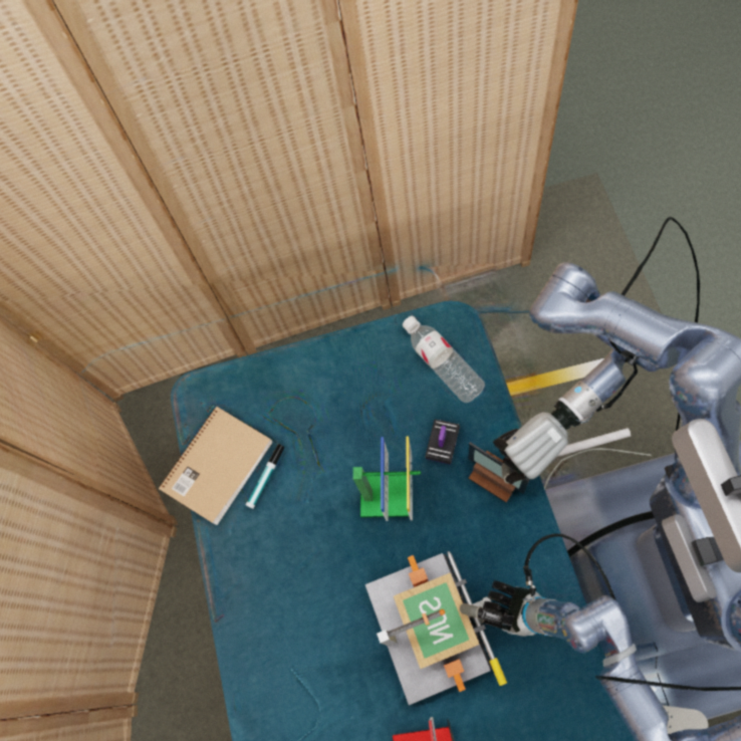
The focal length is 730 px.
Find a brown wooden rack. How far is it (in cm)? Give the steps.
Position in the image: (488, 476)
Edges: (472, 470), (511, 494)
Span in pixels = sqrt((511 - 472)**2 + (494 - 470)**2) = 46 px
Physical span ~ 9.1 cm
Distance from the camera = focal length * physical span / span in pixels = 730 * 9.1 / 46 = 144.4 cm
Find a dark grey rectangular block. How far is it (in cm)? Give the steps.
Position in the image: (443, 442)
Edges: (437, 461), (447, 421)
Span in pixels = sqrt((447 - 437)**2 + (461 - 421)**2) = 41 px
Physical span ~ 8.5 cm
Distance from the camera = focal length * physical span / span in pixels = 730 * 8.5 / 41 = 151.3 cm
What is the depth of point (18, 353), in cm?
182.5
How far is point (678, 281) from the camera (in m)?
2.43
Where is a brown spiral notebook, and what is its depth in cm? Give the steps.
Position in the image: (220, 450)
Edges: (187, 506), (243, 422)
Span in pixels = sqrt((243 - 187)**2 + (506 - 422)**2) = 101 px
Physical span ~ 20.7 cm
Distance from the camera = focal length * physical span / span in pixels = 730 * 20.7 / 101 = 149.6 cm
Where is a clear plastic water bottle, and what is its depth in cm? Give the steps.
Position in the image: (436, 343)
Edges: (411, 326), (477, 396)
Span in pixels = sqrt((477 - 411)**2 + (396 - 326)**2) = 96 px
Physical span ~ 20.7 cm
Distance from the camera = focal length * physical span / span in pixels = 730 * 20.7 / 96 = 157.4 cm
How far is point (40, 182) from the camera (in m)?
1.51
